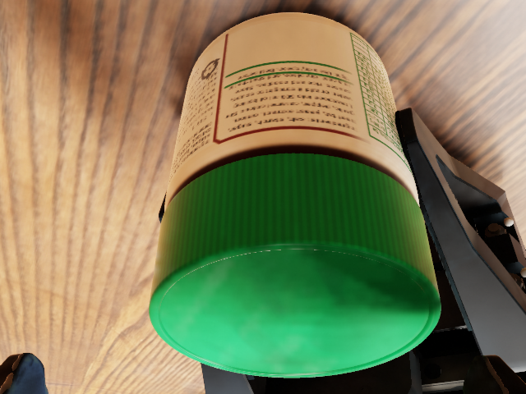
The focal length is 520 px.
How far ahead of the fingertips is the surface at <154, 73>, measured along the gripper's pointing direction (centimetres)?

Roughly 9.7 centimeters.

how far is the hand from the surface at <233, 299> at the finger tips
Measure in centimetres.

Roughly 1.6 centimeters.

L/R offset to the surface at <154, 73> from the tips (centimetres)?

3.5 centimeters left.

